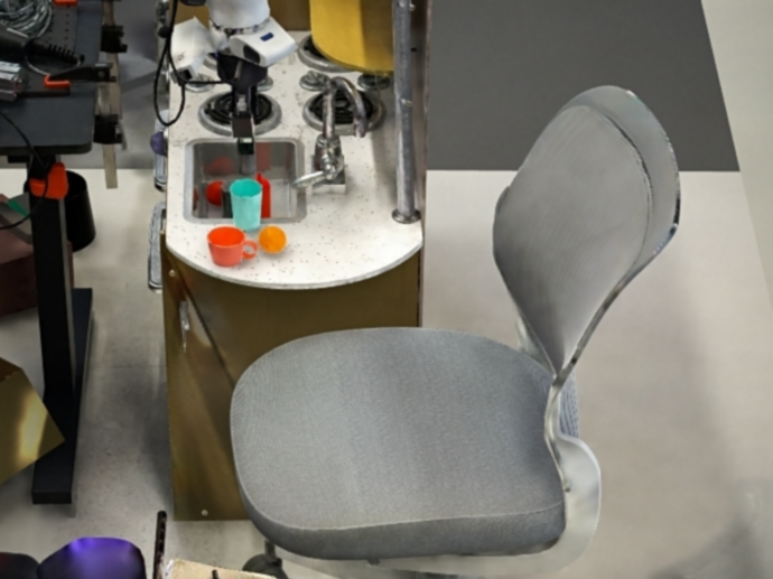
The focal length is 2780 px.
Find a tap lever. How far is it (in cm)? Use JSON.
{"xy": [304, 180], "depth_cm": 422.6}
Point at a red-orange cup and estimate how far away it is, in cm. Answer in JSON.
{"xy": [227, 248], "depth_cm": 405.9}
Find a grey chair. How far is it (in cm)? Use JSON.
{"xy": [393, 431], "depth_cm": 390.1}
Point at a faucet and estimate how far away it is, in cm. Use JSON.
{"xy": [354, 93], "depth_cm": 414.0}
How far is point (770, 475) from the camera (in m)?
4.599
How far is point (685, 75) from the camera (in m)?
5.703
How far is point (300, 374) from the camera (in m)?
4.013
